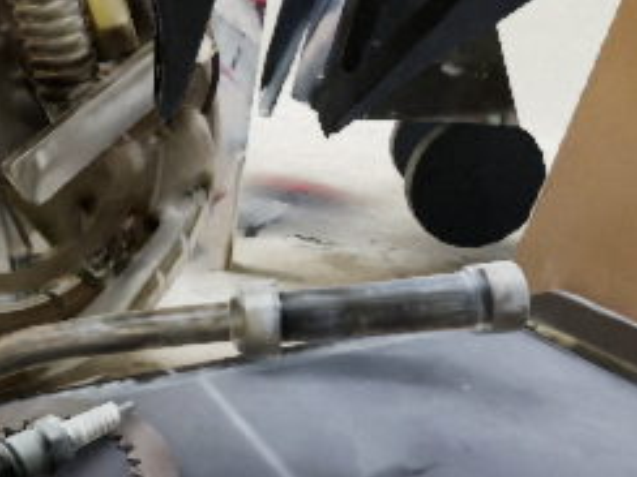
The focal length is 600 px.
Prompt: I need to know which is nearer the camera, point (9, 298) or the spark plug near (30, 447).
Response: The spark plug near (30, 447).

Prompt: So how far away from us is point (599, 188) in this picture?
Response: 0.509 m.

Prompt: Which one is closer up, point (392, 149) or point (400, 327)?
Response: Point (400, 327).

